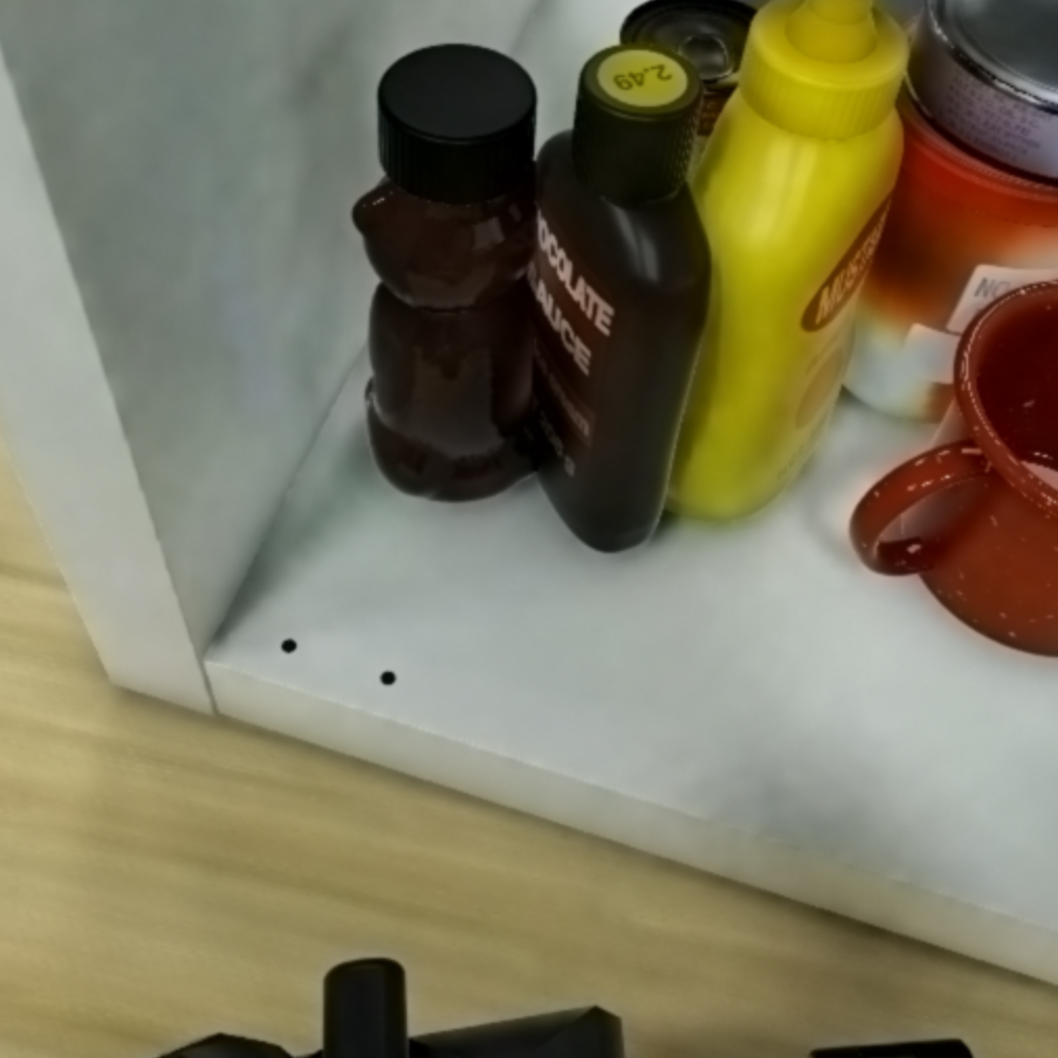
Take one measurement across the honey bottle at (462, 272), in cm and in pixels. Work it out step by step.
Physical size ≈ 4.1 cm
Endpoints: (375, 273), (525, 272)
Size in the image = √((525 - 375)² + (273 - 272)²) = 150 px
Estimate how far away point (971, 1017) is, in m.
0.361
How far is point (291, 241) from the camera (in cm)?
35.7
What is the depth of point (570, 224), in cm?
32.1
